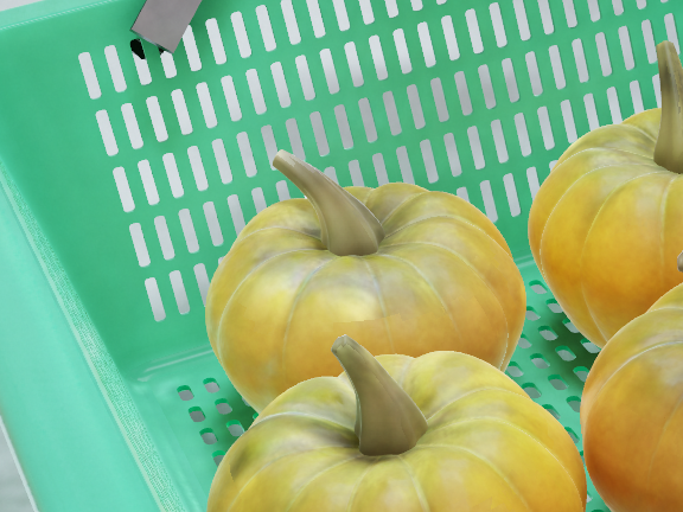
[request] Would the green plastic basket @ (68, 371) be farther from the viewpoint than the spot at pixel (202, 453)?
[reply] no
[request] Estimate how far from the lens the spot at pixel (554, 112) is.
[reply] The spot at pixel (554, 112) sits about 0.619 metres away.
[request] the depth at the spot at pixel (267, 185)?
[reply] Its depth is about 0.600 metres.
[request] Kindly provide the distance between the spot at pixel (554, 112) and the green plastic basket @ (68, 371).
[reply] approx 0.238 metres
